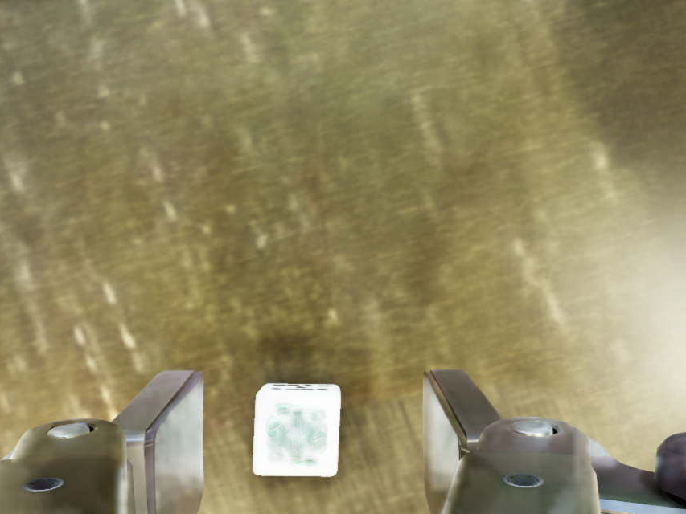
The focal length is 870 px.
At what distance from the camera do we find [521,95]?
0.18m

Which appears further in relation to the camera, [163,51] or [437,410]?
[163,51]

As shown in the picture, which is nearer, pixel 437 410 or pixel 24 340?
pixel 437 410

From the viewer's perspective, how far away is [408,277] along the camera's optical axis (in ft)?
0.59

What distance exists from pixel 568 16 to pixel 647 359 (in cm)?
7.3

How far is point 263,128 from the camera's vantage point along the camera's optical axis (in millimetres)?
179

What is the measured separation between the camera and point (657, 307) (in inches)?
7.07

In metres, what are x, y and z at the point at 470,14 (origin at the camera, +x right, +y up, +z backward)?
(0.026, 0.050, -0.180)

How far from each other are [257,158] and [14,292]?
0.187ft

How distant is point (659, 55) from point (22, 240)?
0.14 metres

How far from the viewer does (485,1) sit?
7.09 inches

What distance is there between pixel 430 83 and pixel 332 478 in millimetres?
84

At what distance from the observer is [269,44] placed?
0.18 m

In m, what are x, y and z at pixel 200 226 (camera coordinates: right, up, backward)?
(-0.029, 0.006, -0.179)

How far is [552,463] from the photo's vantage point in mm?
74

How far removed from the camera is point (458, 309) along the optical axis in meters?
0.18
